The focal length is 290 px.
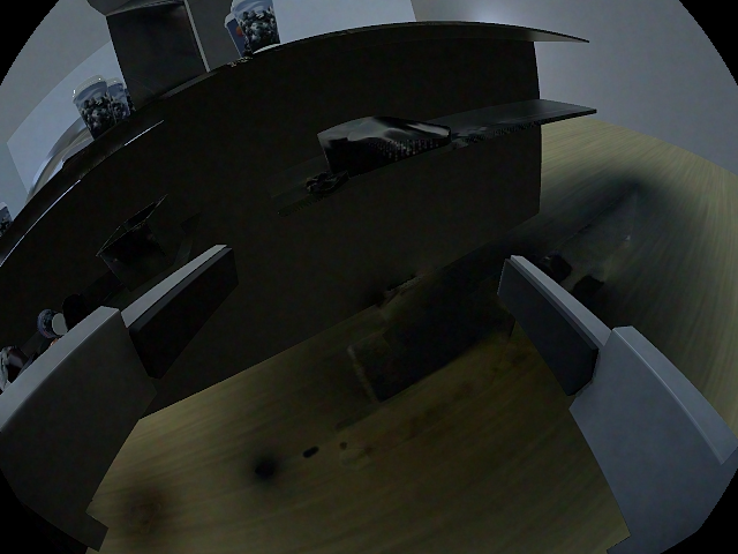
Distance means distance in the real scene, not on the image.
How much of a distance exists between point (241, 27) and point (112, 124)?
1.108ft

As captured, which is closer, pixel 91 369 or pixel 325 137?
pixel 91 369

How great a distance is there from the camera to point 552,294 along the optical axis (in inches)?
2.27

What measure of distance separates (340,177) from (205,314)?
0.562 meters

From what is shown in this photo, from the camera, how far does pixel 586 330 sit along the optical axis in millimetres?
45

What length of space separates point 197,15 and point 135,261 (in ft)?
2.264

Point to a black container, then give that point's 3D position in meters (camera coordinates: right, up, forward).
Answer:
(144,245), at (-0.474, 0.067, 0.473)

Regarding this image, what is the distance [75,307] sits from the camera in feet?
1.498

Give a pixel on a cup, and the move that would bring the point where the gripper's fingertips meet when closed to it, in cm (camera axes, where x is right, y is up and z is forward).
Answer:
(253,27), offset (-22.4, 48.2, 29.0)

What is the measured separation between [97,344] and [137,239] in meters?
0.621

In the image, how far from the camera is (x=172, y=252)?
1.778ft

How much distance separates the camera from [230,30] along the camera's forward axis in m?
0.422

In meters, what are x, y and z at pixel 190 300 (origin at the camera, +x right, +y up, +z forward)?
(-0.042, -0.006, 0.058)

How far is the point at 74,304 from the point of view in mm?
458

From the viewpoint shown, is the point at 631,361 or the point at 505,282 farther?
the point at 505,282

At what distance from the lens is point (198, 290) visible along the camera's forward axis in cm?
6.2

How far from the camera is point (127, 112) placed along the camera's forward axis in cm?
43.0

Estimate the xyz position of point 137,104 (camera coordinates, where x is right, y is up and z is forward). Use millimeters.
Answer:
(-504, 376, 398)
